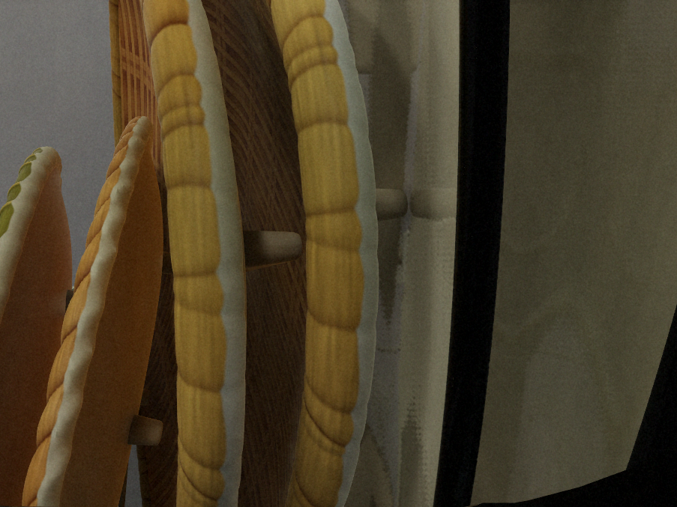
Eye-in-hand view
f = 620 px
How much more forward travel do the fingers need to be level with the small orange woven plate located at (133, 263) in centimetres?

7.2 cm

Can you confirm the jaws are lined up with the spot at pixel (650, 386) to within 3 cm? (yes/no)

No

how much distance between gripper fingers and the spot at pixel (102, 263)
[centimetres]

6.4 cm

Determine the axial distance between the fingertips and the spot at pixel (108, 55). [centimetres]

34.8 cm

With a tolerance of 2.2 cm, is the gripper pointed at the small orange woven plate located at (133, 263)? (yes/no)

No

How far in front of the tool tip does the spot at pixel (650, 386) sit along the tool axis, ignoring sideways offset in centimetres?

1.0 cm

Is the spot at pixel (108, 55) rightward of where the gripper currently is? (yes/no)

No

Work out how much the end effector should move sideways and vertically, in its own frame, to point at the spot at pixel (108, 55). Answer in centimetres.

11.3 cm to the left, then 5.0 cm up

